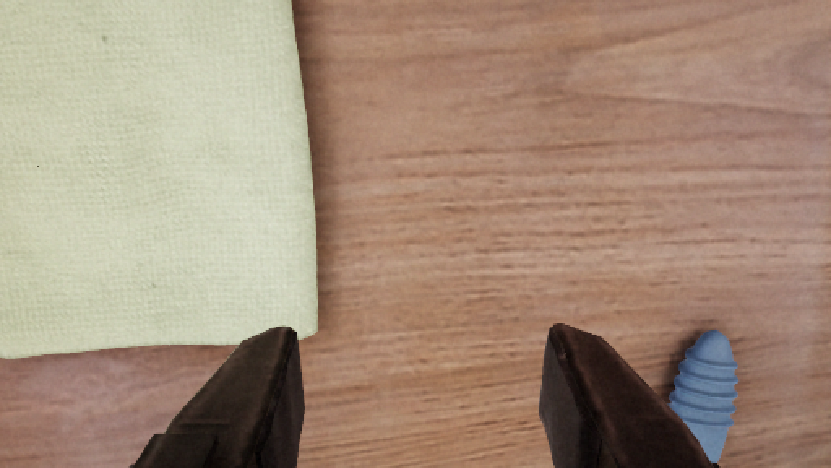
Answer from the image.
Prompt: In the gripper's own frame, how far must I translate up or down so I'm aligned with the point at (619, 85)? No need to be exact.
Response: up: 5 cm

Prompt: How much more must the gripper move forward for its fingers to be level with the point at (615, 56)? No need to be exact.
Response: 7 cm

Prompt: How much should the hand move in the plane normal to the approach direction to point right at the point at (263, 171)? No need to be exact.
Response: left: 5 cm; up: 3 cm

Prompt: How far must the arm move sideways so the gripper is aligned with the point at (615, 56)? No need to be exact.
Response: right: 6 cm

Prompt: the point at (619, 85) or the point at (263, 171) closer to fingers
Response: the point at (263, 171)

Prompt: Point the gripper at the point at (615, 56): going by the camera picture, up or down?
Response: up

